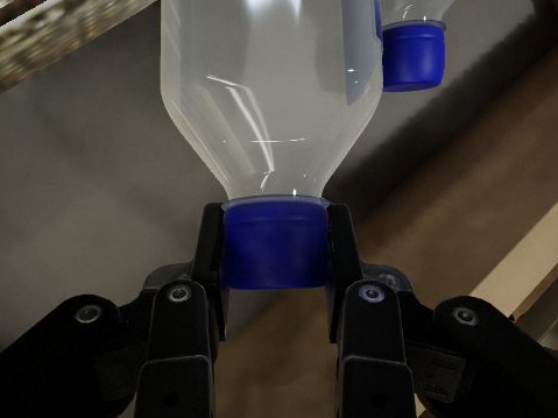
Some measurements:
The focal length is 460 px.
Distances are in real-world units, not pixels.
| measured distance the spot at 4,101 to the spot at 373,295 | 0.152 meters. |
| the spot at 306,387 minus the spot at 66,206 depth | -0.027 meters. |
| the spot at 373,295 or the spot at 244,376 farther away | The spot at 244,376. |
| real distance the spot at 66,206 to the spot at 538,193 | 0.178 meters. |
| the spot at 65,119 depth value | 0.178 meters. |
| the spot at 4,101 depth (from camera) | 0.170 meters. |
